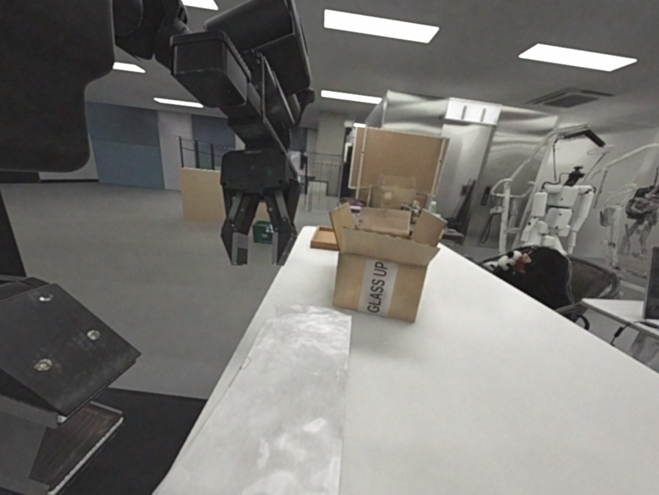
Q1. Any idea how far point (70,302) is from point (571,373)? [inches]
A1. 19.4

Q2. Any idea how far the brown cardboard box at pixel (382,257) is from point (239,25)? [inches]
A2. 13.8

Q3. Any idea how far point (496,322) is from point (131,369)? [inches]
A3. 60.9

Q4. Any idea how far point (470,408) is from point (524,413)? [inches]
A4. 2.3

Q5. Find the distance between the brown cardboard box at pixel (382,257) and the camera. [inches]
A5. 13.6

